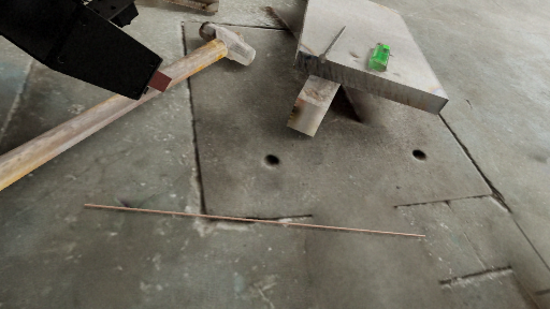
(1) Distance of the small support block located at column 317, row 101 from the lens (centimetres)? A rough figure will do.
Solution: approx. 36 centimeters
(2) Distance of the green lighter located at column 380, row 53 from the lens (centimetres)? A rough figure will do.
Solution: approx. 41 centimeters
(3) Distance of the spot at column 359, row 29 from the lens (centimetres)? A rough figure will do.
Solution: approx. 49 centimeters
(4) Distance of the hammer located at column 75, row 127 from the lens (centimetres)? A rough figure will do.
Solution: approx. 29 centimeters
